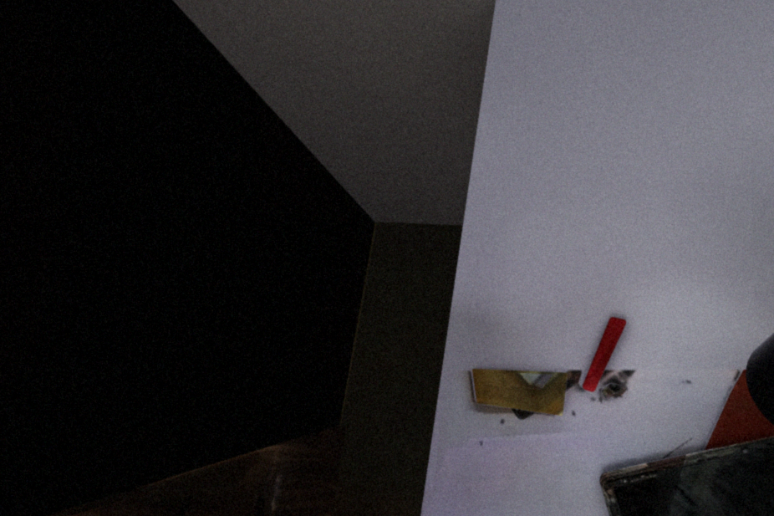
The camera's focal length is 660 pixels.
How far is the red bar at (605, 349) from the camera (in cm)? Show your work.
Actual size ~ 7.4 cm
Opposite edges: (589, 391), (619, 317)
Size in the image = sqrt((619 - 589)**2 + (391 - 317)**2) = 80 px
Depth = focal length * actual size / size in the image = 660 * 7.4 / 80 = 61.0 cm
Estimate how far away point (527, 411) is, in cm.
62.6
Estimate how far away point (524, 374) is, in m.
0.630
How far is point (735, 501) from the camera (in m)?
0.543
